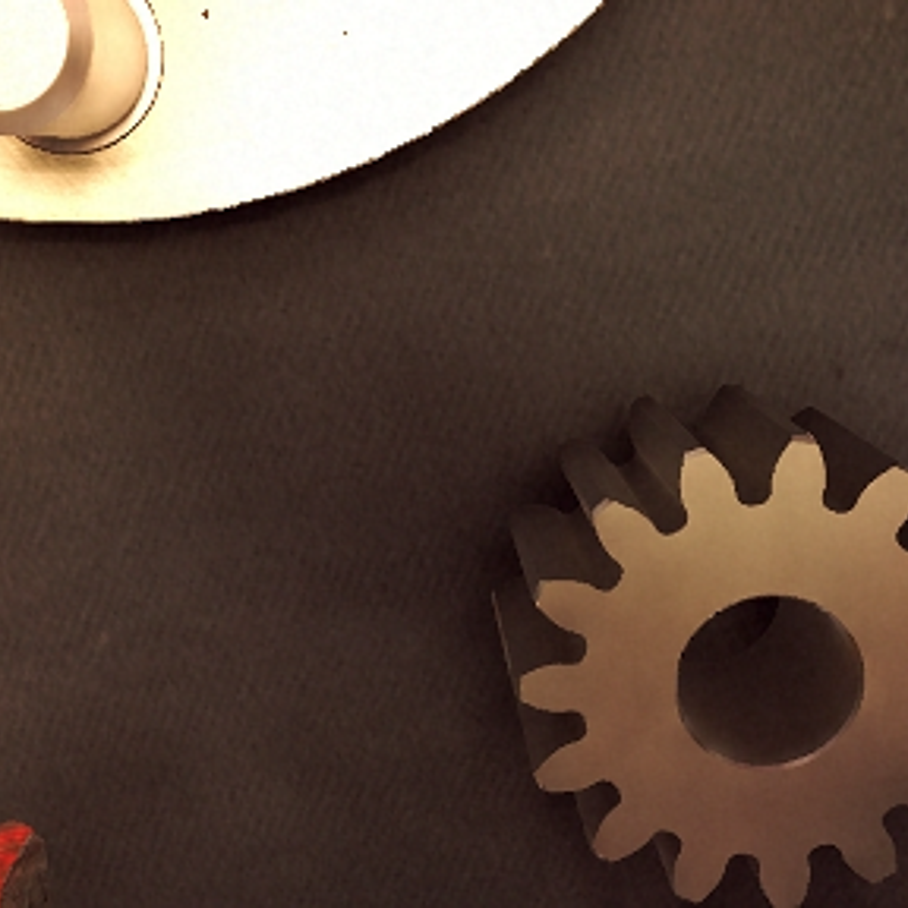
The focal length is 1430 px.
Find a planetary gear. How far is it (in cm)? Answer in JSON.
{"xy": [654, 723], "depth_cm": 12.2}
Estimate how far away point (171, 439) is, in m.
0.144
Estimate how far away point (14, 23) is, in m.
0.104
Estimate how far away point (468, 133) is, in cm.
13.7
